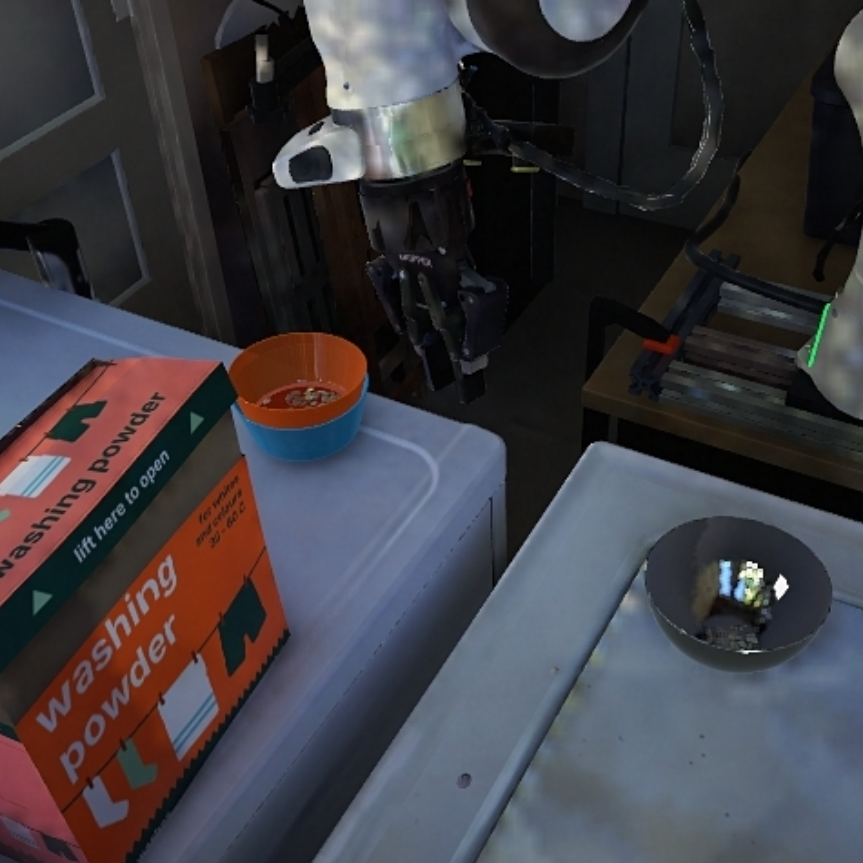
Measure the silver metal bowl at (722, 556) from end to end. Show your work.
Actual span ≈ 12.1 cm
Endpoints: (646, 595), (831, 595)
Span in pixels = 831 − 646 = 185 px
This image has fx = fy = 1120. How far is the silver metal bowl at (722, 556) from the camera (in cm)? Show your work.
Distance from the camera = focal length × actual span ÷ span in pixels = 1120 × 12.1 ÷ 185 = 73.3 cm
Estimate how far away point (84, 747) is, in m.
0.606
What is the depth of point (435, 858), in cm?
67.7
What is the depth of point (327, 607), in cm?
82.5
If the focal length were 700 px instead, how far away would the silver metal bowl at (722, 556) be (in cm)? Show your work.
Distance from the camera = focal length × actual span ÷ span in pixels = 700 × 12.1 ÷ 185 = 45.8 cm
